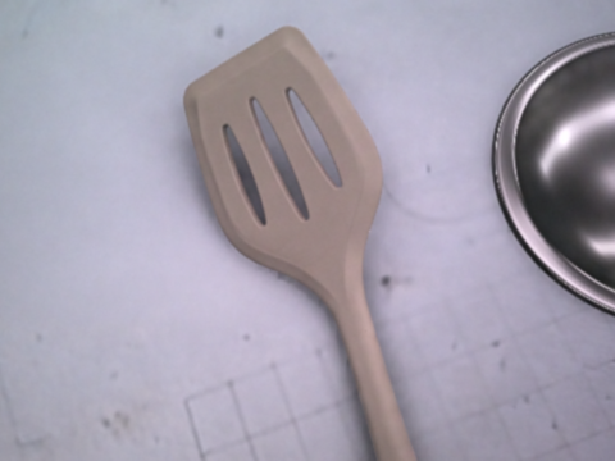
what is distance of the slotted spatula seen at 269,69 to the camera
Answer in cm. 34
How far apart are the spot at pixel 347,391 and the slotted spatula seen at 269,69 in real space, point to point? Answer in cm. 14
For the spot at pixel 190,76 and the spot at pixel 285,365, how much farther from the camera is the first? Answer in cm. 6
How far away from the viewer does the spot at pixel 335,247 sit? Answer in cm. 34
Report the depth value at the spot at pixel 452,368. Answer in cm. 34
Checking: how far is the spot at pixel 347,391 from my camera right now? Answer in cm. 33
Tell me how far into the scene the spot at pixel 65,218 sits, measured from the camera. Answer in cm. 37
